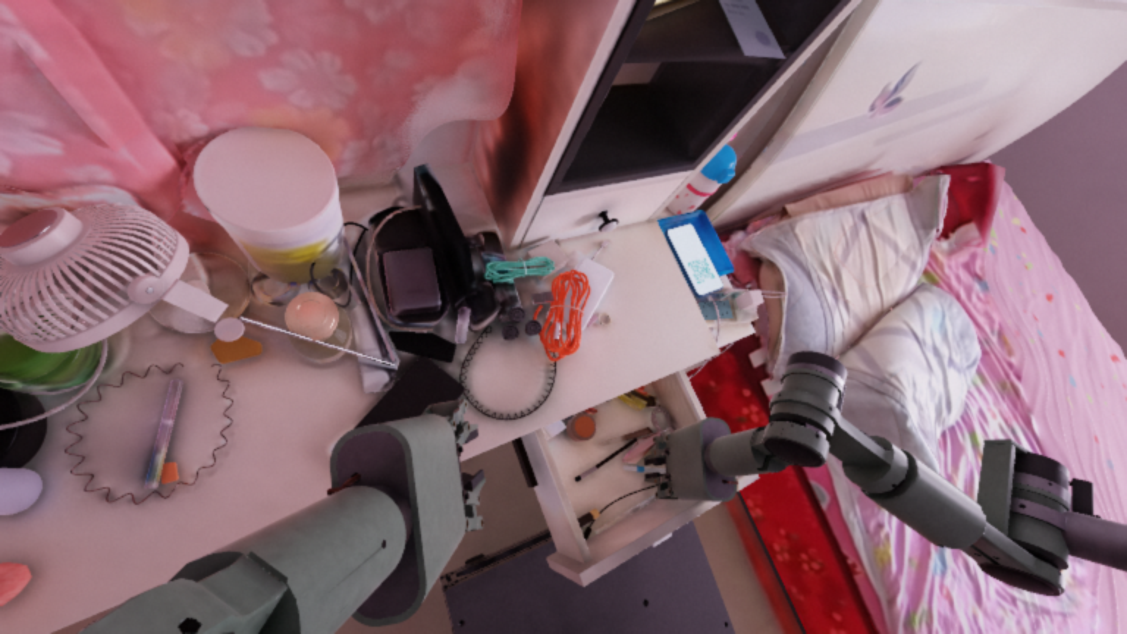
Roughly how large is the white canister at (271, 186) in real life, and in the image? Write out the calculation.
Actual size ≈ 12.1 cm
Endpoints: (266, 250), (277, 129)
Size in pixels = √((277 - 266)² + (250 - 129)²) = 121 px
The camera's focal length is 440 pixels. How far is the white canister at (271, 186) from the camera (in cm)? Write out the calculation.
Distance = focal length · actual size / size in pixels = 440 · 12.1 / 121 = 44.0 cm
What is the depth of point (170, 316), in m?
0.461
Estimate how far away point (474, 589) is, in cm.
79.8
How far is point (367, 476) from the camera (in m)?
0.234
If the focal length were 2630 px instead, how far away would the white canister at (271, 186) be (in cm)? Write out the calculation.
Distance = focal length · actual size / size in pixels = 2630 · 12.1 / 121 = 263.0 cm
